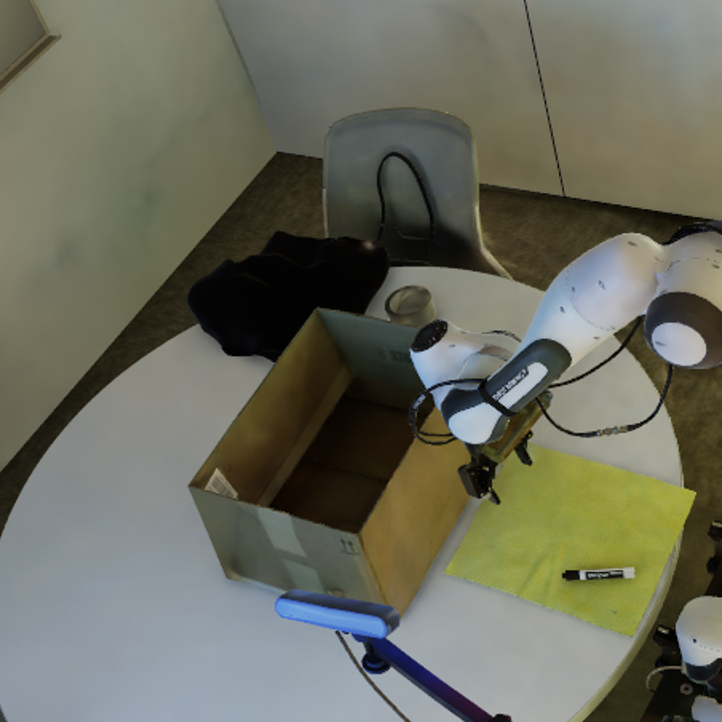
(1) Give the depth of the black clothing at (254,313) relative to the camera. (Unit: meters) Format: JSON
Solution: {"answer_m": 2.82}
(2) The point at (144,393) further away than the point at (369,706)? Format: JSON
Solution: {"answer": true}
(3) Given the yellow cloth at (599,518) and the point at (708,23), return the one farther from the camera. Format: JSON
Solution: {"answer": "point at (708,23)"}
